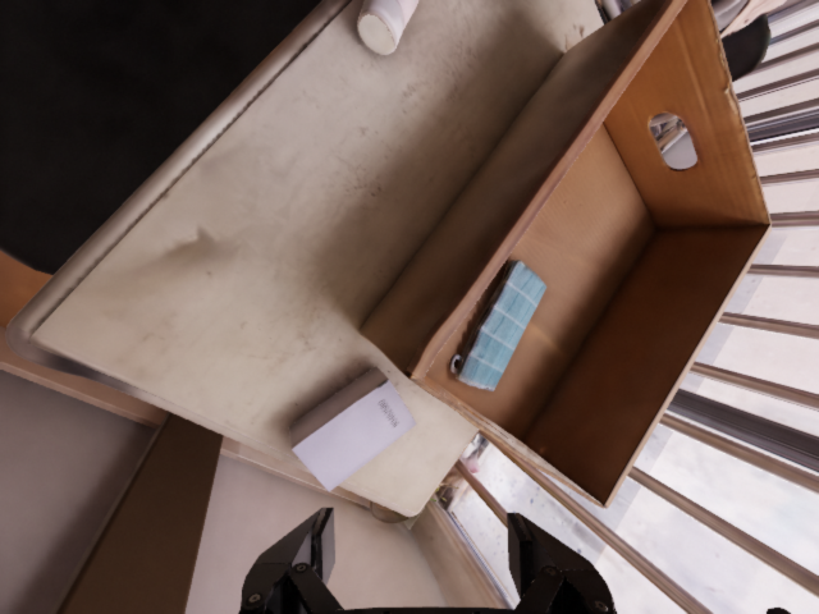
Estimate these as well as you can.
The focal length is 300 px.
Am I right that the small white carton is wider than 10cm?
no
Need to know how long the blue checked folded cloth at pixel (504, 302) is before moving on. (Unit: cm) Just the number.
13.7
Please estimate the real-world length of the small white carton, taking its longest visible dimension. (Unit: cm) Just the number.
9.0
